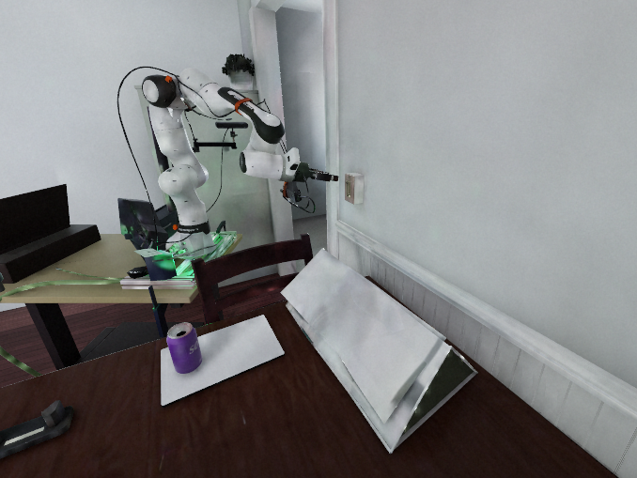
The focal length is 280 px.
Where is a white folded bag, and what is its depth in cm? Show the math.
Position in the image: (346, 311)
Edges: (302, 270), (433, 412)
Apparent span = sqrt((433 - 302)^2 + (412 - 270)^2) = 193 px
Actual span: about 55.7 cm
Depth = focal length * actual span / apparent span = 280 * 55.7 / 193 = 80.8 cm
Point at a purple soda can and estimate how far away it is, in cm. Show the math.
Position in the image: (176, 341)
Edges: (178, 324), (190, 372)
Apparent span = sqrt((190 - 178)^2 + (372 - 324)^2) = 49 px
Actual span: about 12.8 cm
Depth = focal length * actual span / apparent span = 280 * 12.8 / 49 = 73.1 cm
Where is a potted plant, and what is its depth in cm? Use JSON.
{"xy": [243, 72], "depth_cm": 211.3}
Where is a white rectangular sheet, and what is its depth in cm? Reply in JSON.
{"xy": [229, 355], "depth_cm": 78.1}
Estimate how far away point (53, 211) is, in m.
1.331
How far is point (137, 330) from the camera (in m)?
1.649
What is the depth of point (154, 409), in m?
0.643
